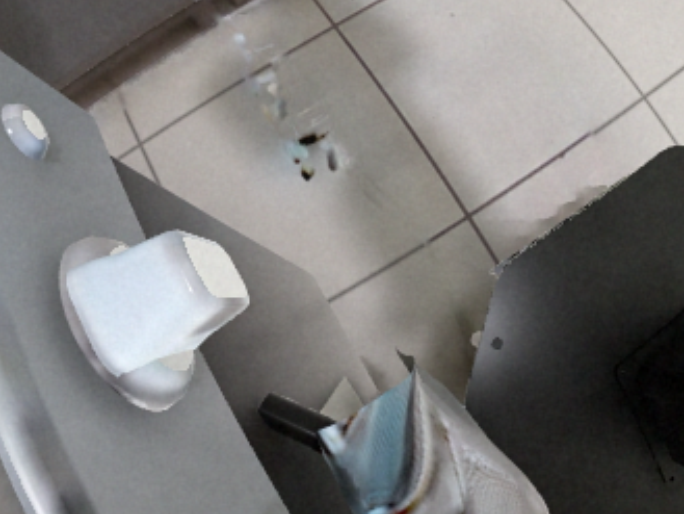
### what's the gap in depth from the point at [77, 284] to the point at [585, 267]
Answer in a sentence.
Along the optical axis, the point at [585, 267] lies beyond the point at [77, 284] by 46.9 centimetres.

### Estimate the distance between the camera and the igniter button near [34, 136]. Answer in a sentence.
The igniter button near [34, 136] is at a depth of 9.3 centimetres.

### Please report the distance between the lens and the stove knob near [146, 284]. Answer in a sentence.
The distance between the lens and the stove knob near [146, 284] is 7.5 centimetres.

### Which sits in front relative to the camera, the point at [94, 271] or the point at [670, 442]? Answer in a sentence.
From the camera's viewpoint, the closer of the point at [94, 271] and the point at [670, 442] is the point at [94, 271].

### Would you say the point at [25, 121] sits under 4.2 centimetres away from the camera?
Nope.

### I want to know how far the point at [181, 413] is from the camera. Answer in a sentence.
From the look of it, the point at [181, 413] is 10.3 centimetres from the camera.

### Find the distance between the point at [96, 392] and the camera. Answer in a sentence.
The distance between the lens and the point at [96, 392] is 7.7 centimetres.

